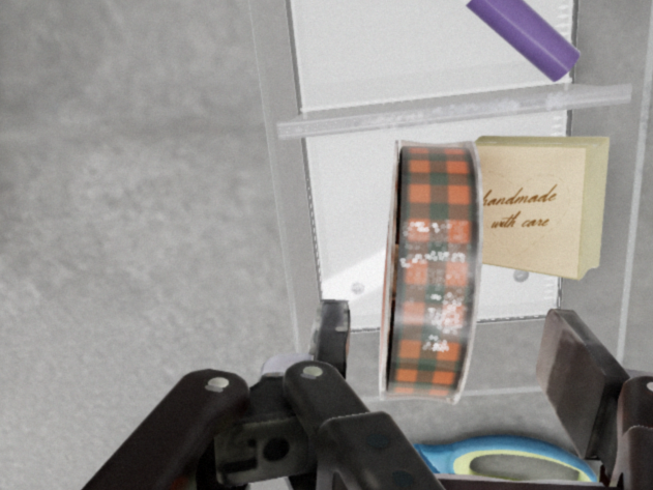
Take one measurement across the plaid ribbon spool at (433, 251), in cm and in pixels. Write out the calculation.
Physical size: about 8.8 cm
Edge pixels: (423, 399), (441, 143)
Apparent size = sqrt((441 - 423)^2 + (399 - 143)^2) = 257 px
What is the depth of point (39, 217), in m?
0.286
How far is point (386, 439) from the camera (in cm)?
9.5
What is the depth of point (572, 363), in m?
0.145
